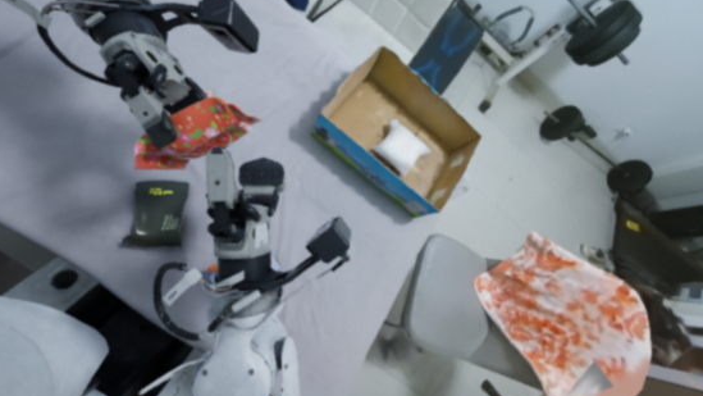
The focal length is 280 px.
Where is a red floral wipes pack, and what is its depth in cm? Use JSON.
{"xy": [206, 127], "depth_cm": 28.0}
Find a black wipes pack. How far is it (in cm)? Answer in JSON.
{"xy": [151, 208], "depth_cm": 48.9}
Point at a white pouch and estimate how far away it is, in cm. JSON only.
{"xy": [401, 148], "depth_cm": 68.1}
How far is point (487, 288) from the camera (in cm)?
111.9
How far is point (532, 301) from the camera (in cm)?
98.9
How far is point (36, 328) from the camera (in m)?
0.312
